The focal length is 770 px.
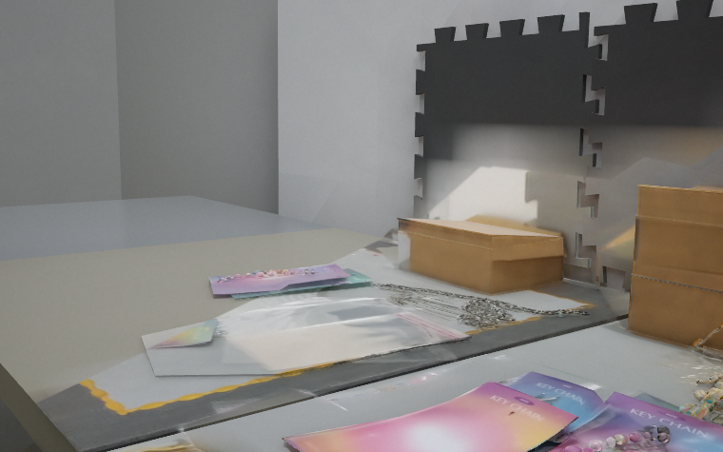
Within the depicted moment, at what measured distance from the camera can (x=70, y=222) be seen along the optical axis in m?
1.327

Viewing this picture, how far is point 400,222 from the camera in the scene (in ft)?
3.103

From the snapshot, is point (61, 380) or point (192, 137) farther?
point (192, 137)

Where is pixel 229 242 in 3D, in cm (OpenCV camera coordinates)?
(-19.5, 2.4, 114.3)

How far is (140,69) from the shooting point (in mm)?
2001

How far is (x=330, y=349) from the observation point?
0.624 m

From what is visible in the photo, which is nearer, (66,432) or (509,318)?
(66,432)

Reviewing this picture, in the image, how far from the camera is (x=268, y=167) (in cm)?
151.2

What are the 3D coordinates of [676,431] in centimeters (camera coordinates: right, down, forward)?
(18.7, 12.2, 45.7)

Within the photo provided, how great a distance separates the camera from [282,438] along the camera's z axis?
45.2 centimetres

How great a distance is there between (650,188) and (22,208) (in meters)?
1.227

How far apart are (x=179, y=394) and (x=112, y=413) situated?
4.9 cm

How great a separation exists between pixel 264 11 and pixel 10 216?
1.969 feet

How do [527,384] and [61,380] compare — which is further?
[61,380]

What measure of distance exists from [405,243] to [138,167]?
1316 mm

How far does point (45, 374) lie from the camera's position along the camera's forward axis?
1.866 feet

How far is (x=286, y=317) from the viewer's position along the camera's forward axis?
72.1cm
